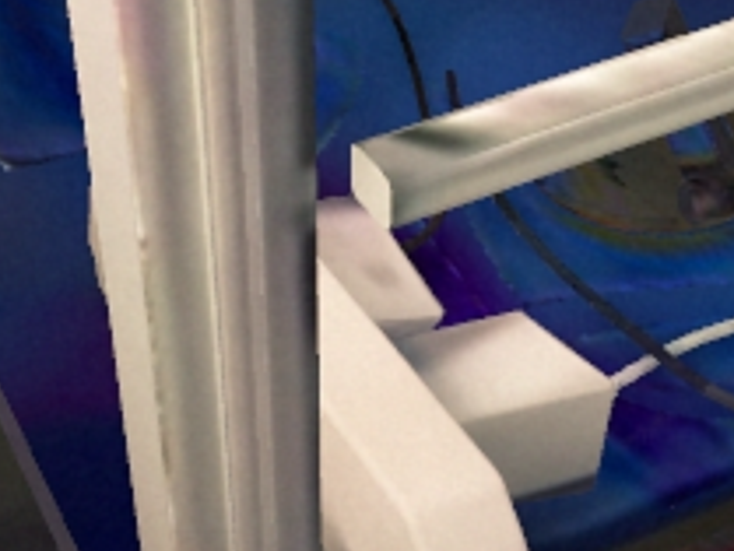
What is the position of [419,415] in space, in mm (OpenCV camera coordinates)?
(15, 40, 480)

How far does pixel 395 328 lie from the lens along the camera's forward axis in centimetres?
59.0

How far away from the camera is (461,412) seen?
0.516 m

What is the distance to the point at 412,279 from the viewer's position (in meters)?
0.593

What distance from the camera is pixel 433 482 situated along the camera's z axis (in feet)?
1.518

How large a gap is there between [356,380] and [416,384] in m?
0.017

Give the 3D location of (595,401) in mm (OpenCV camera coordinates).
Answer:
(70, 39, 529)

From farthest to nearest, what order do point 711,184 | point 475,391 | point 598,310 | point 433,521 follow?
1. point 711,184
2. point 598,310
3. point 475,391
4. point 433,521

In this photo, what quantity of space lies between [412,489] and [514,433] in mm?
74

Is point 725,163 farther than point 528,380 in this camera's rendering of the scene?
Yes

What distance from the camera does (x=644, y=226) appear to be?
64.9 cm

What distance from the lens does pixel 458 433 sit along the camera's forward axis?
47.6cm

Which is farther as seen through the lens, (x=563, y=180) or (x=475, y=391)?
(x=563, y=180)

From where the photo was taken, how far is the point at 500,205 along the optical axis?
0.649 meters

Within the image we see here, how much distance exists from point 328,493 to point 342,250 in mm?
118

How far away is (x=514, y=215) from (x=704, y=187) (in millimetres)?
71

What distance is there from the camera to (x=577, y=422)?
53.3 cm

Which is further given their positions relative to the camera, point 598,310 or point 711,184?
point 711,184

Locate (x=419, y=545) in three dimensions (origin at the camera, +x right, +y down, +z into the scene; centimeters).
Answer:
(1.4, 7.2, 45.4)

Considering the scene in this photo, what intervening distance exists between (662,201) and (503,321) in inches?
5.38

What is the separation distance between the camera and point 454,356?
0.533 meters

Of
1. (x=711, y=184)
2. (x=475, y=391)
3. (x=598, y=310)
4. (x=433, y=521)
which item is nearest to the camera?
(x=433, y=521)
